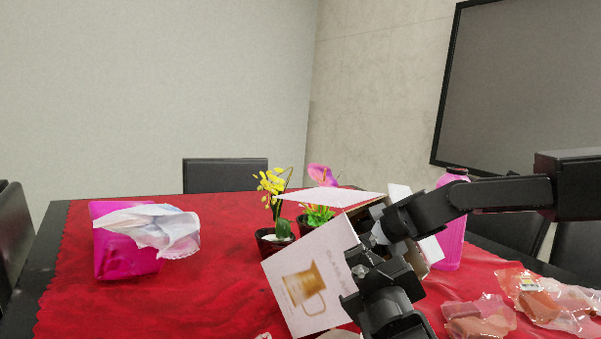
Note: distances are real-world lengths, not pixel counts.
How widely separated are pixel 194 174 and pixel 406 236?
1253mm

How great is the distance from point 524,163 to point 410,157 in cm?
77.0

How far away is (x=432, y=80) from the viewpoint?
2.339m

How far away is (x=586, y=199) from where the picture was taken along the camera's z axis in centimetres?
54.0

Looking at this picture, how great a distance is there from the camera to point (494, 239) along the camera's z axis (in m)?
1.574

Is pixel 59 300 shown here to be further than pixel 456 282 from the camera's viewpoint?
No

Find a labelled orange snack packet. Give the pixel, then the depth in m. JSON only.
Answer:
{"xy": [541, 301], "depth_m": 0.846}

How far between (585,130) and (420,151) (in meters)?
0.948

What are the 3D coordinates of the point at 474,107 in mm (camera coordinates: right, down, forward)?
(1001, -358, 2076)

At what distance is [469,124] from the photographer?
210.6 centimetres

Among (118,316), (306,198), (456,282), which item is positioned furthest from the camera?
(456,282)

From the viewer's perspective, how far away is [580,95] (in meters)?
1.620

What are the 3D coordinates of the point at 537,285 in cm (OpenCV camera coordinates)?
(58.3, 28.5, 88.8)

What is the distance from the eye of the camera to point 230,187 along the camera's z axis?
1.766m

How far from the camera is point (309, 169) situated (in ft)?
3.373

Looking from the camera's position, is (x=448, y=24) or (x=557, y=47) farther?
(x=448, y=24)

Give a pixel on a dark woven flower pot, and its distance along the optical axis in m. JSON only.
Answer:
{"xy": [283, 236], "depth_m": 0.995}

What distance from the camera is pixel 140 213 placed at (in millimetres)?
862

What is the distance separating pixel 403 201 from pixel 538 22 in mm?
1699
